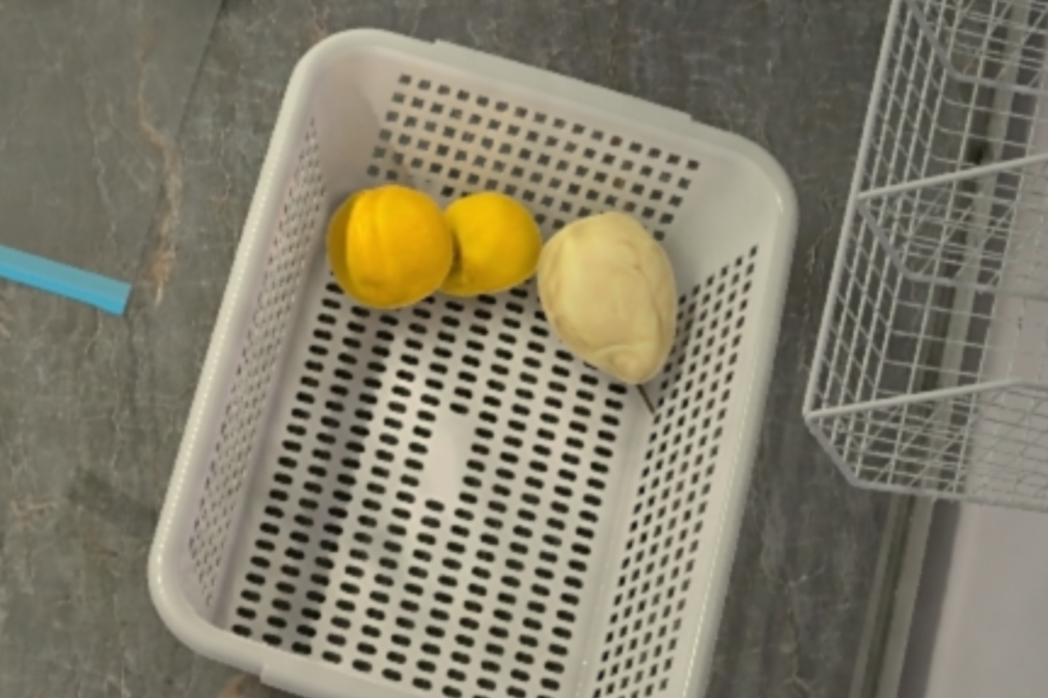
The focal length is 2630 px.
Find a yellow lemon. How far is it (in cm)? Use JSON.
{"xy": [482, 261], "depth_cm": 136.8}
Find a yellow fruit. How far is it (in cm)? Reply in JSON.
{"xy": [375, 268], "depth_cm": 134.7}
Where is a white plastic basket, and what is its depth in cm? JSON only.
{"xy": [728, 193], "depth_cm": 136.0}
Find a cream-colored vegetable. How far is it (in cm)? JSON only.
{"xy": [606, 305], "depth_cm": 134.6}
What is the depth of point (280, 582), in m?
1.345
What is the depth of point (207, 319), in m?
1.392
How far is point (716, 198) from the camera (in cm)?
136.6
